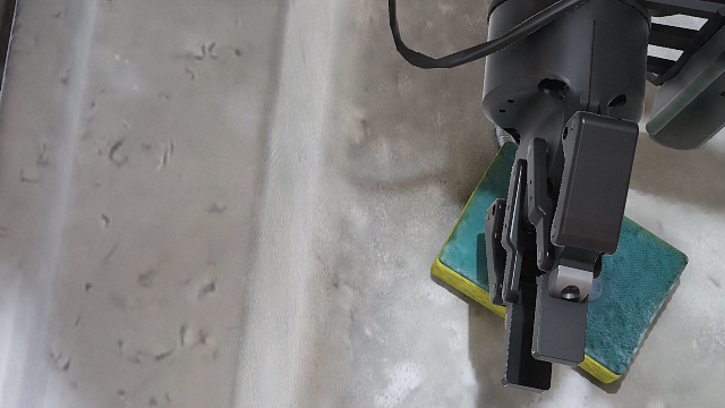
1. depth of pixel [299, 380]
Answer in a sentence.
The photo places pixel [299, 380] at a depth of 103.8 centimeters.
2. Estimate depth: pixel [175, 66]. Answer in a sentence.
The distance from the camera to pixel [175, 66] is 97.0 centimeters.
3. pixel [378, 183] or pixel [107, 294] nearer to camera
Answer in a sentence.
Between pixel [378, 183] and pixel [107, 294], the one more in the foreground is pixel [107, 294].
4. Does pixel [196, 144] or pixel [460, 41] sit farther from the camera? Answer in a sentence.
Between pixel [196, 144] and pixel [460, 41], the object deeper in the scene is pixel [460, 41].
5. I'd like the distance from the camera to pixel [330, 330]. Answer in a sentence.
Pixel [330, 330] has a depth from the camera of 106.0 centimeters.
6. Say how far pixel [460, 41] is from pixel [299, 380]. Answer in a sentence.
As the crow flies, pixel [460, 41] to pixel [299, 380] is 21.3 centimeters.
